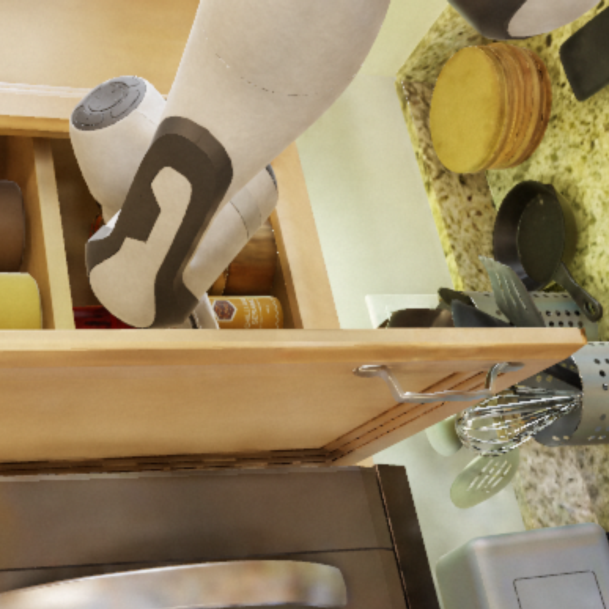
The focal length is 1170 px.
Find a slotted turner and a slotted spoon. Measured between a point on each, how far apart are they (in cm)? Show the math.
Slotted turner: at (526, 318), depth: about 127.8 cm
Slotted spoon: at (469, 498), depth: about 132.4 cm
Gap across the image: about 21.0 cm
Depth gap = 132.4 - 127.8 = 4.6 cm
Straight-line distance = sqrt(gap across the image^2 + depth gap^2) = sqrt(21.0^2 + 4.6^2) = 21.5 cm
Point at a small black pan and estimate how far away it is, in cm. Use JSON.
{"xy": [540, 221], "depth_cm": 161.4}
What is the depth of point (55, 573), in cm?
84.9
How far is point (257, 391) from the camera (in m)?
0.805
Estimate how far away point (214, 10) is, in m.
0.689
